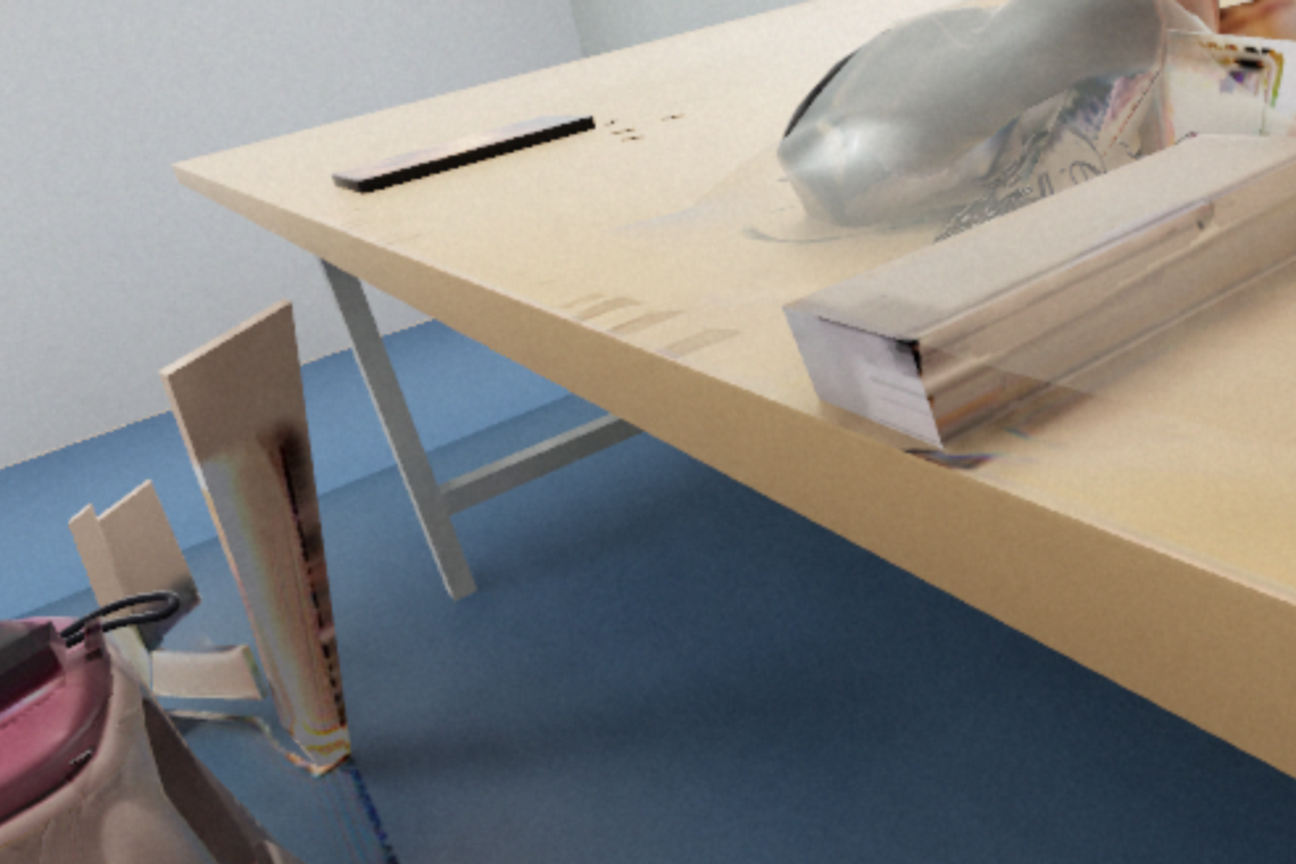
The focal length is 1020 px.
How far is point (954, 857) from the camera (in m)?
1.020
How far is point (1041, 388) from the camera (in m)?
0.177
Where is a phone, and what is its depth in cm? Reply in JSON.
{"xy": [443, 159], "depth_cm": 65.6}
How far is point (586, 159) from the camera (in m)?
0.577
